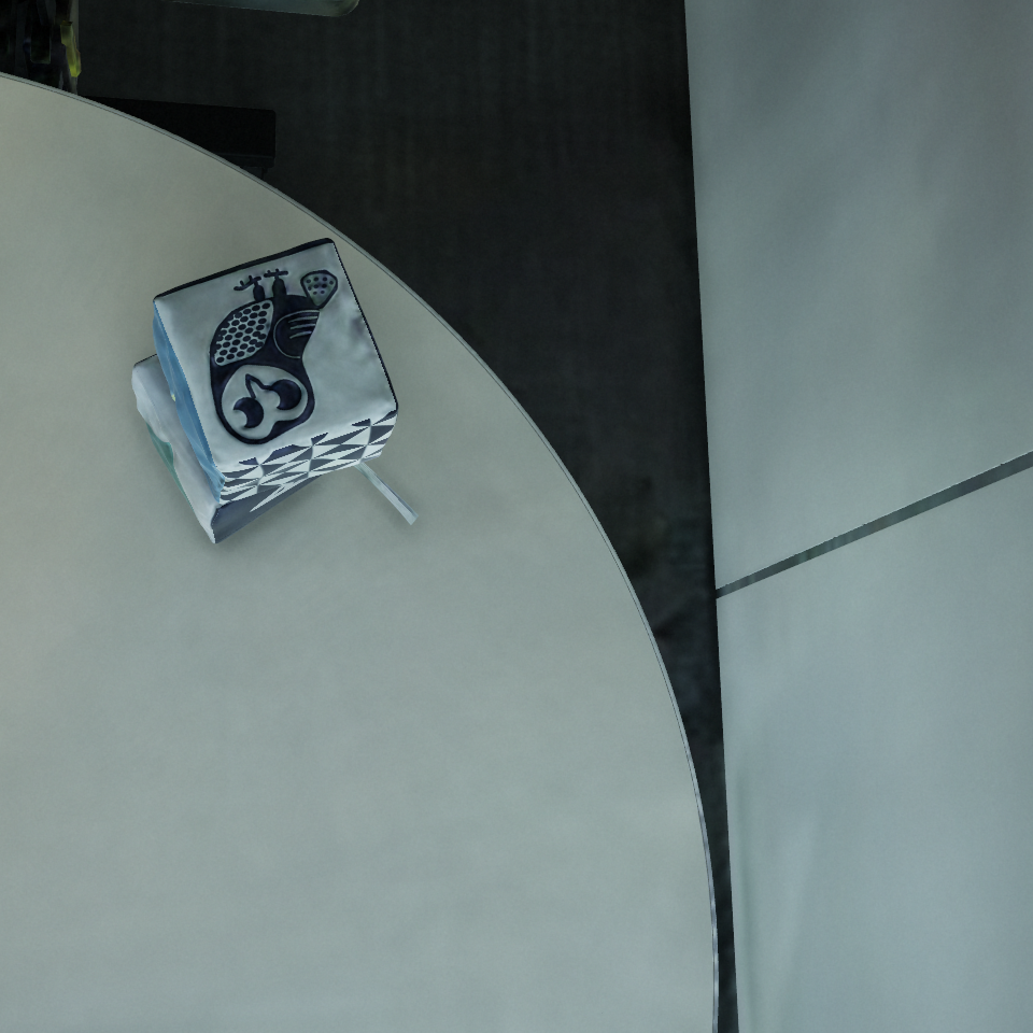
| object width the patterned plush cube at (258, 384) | 8.6cm |
